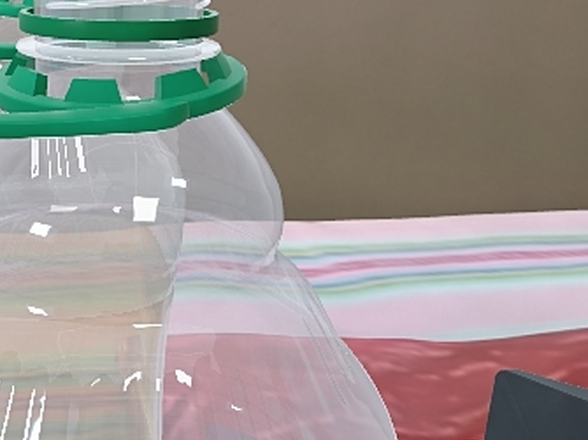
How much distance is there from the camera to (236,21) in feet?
2.57

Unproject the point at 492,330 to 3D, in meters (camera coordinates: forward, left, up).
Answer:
(0.660, -0.137, -0.080)

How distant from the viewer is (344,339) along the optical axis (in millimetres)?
581

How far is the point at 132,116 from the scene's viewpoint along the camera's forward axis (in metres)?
0.13

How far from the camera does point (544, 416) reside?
10.9 cm

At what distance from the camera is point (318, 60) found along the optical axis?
2.681ft

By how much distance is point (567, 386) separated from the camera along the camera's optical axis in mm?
109

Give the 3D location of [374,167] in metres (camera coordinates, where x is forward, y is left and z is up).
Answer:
(0.849, -0.073, 0.055)

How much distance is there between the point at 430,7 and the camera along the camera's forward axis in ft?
2.79

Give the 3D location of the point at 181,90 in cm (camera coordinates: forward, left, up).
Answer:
(14.1, 2.0, 2.3)

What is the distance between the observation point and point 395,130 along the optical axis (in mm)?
853

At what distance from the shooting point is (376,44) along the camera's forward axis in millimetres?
836
